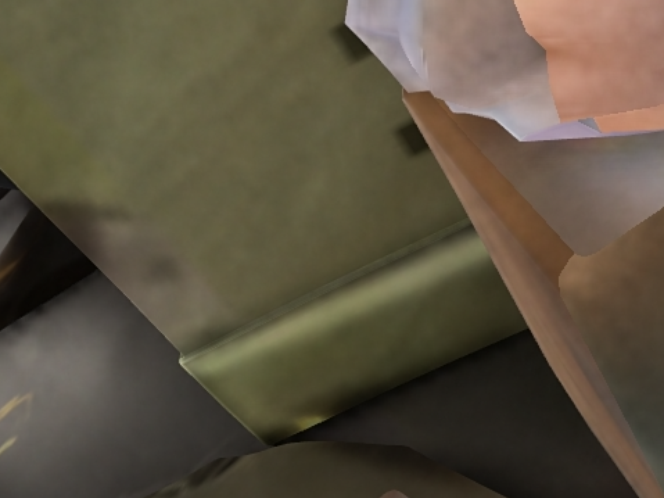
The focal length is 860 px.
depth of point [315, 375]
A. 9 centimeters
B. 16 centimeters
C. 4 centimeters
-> B.
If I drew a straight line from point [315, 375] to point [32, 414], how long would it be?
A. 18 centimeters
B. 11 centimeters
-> B.
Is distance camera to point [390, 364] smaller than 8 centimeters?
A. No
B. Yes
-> A.
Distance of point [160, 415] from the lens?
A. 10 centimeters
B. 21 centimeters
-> B.
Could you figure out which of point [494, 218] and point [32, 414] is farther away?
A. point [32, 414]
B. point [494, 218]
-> A.
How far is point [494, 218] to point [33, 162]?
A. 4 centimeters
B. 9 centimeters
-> B.
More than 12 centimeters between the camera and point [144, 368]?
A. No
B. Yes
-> B.
